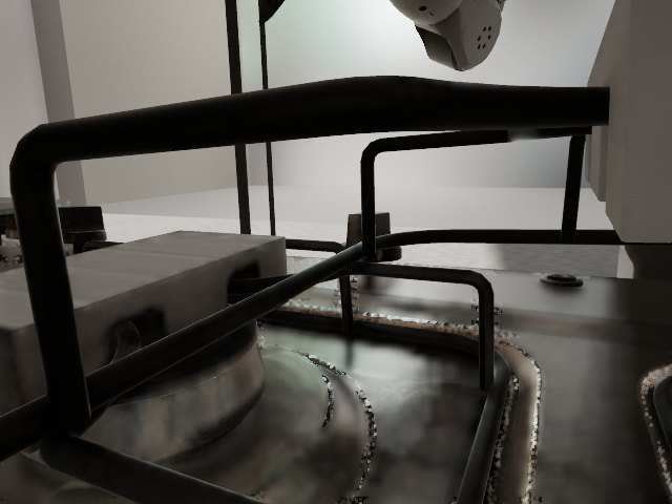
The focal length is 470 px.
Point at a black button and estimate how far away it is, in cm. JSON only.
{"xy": [554, 280], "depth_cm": 25.4}
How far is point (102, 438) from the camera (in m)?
0.102
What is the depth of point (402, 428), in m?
0.133
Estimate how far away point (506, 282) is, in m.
0.265
